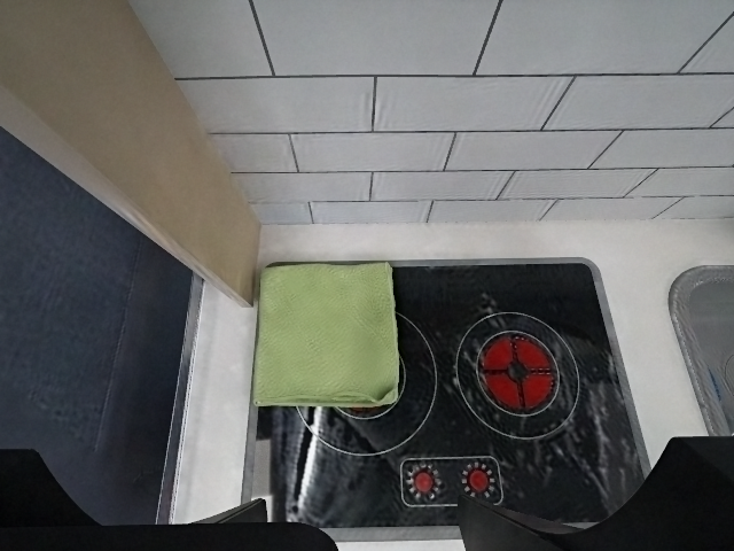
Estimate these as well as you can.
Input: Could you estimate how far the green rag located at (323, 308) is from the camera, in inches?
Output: 10.7
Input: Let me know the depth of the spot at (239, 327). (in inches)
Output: 11.0
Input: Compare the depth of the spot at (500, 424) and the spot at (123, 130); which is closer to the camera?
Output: spot at (123, 130)
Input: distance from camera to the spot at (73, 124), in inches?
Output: 4.3
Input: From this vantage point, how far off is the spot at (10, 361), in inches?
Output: 9.6
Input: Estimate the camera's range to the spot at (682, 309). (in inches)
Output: 11.1
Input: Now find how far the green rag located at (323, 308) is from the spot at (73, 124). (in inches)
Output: 7.4
